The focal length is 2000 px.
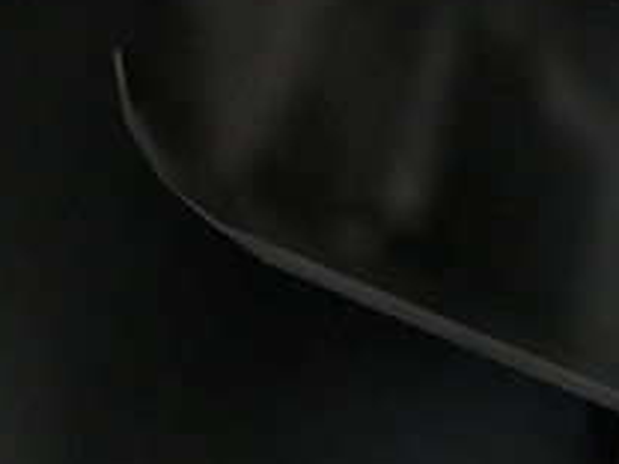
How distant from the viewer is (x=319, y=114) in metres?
0.11

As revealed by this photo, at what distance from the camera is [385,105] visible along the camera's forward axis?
4.16 inches

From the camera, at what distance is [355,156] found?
106 mm

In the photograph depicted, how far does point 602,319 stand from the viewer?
0.10 metres

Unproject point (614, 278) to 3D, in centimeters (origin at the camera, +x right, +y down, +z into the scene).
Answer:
(1.6, 0.2, 10.4)

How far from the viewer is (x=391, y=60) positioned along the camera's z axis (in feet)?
0.35

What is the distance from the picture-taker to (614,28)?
105 mm

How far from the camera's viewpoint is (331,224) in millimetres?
106

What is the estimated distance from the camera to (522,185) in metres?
0.10

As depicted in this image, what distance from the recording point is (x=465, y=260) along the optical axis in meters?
0.10

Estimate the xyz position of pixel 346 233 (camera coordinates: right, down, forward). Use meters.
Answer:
(0.002, 0.000, 0.106)

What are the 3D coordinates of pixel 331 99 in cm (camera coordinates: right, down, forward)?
(0.1, -0.7, 10.6)
